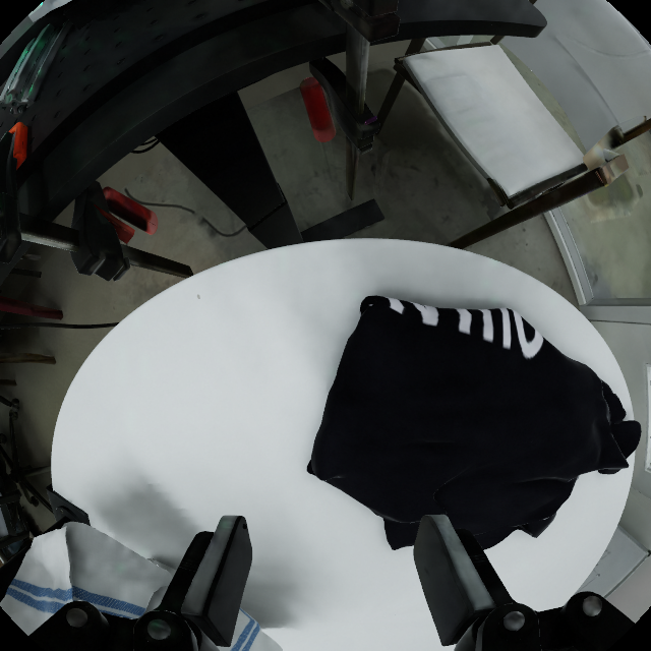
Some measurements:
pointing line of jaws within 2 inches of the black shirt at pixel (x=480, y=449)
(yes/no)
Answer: no
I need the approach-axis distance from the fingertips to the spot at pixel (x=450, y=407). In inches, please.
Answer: 4.6 inches
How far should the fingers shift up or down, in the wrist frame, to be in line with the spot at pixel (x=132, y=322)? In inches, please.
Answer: up: 1.9 inches
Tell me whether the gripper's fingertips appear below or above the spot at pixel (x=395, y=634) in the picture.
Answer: above
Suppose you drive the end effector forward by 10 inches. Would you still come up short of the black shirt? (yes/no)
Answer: no
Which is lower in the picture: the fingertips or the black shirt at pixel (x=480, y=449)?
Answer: the fingertips
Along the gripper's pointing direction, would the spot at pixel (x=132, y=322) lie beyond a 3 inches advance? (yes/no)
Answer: yes
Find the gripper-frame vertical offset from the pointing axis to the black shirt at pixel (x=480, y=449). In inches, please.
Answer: down: 2.0 inches
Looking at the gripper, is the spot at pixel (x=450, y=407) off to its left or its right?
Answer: right
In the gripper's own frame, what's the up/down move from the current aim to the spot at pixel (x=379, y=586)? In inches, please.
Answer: down: 9.7 inches
